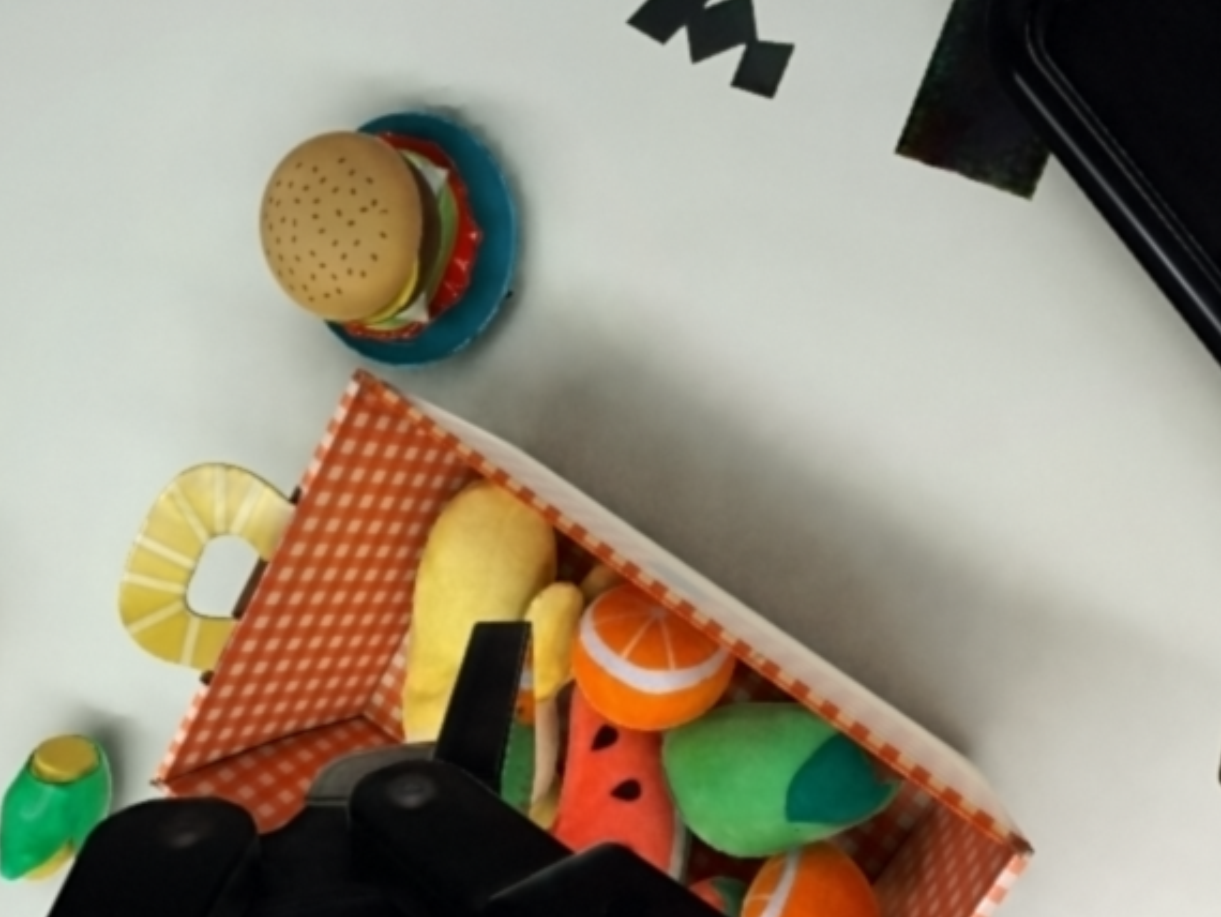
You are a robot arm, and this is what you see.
(1) Am I right that the toy hamburger is wider than 11 cm?
Solution: No
